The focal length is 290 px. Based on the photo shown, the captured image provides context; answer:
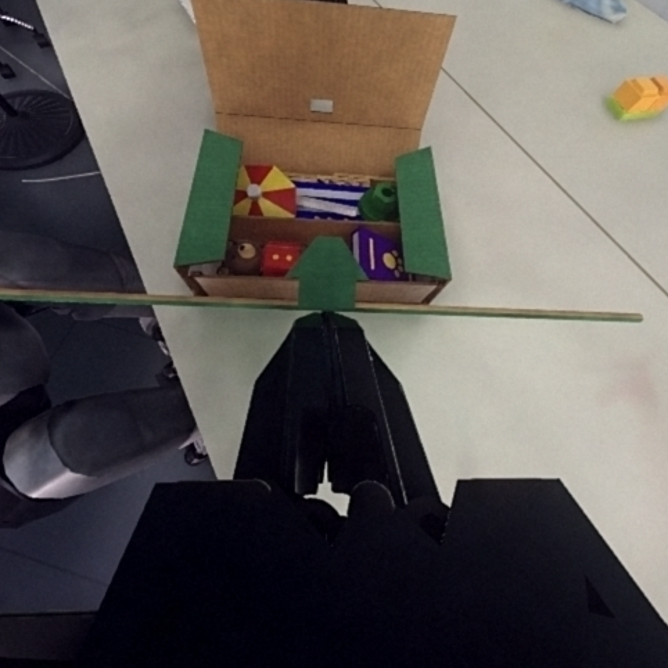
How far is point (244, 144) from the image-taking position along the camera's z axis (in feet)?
0.843

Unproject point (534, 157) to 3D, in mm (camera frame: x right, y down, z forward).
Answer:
(219, -197, 313)

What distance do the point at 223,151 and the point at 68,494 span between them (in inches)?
13.40

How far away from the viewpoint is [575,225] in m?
0.290

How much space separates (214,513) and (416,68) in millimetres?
311

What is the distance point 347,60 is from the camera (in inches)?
8.47

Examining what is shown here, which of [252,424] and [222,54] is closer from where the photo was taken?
[252,424]

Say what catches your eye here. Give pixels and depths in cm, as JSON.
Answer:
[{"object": "cardboard packaging", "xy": [275, 33], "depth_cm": 20.0}]

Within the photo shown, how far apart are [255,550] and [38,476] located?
1.212ft

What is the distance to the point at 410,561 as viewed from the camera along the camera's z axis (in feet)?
0.069

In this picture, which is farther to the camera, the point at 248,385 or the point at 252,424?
the point at 248,385

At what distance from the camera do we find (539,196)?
29.7 centimetres

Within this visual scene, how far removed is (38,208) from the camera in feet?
3.563

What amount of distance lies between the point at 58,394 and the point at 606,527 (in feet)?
4.127

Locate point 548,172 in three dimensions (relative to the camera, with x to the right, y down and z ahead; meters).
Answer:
(0.230, -0.177, 0.308)

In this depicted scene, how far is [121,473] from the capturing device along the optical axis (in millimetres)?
322

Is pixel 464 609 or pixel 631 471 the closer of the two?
pixel 464 609

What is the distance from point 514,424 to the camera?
0.748 feet
